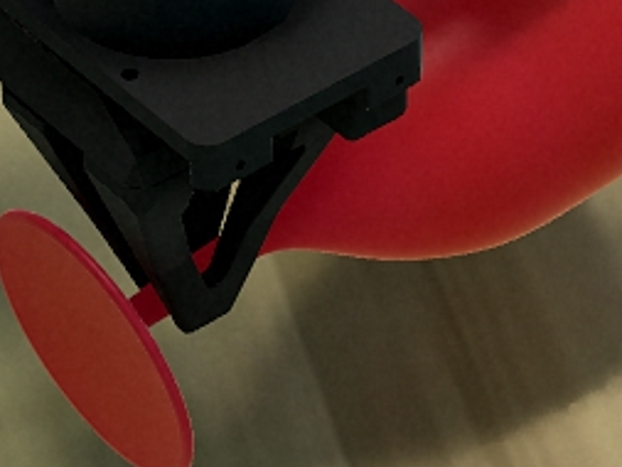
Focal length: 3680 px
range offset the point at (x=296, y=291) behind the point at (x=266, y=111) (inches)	7.3
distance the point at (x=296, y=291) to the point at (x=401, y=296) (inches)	1.1
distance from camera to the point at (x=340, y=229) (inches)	35.2
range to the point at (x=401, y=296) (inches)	38.5
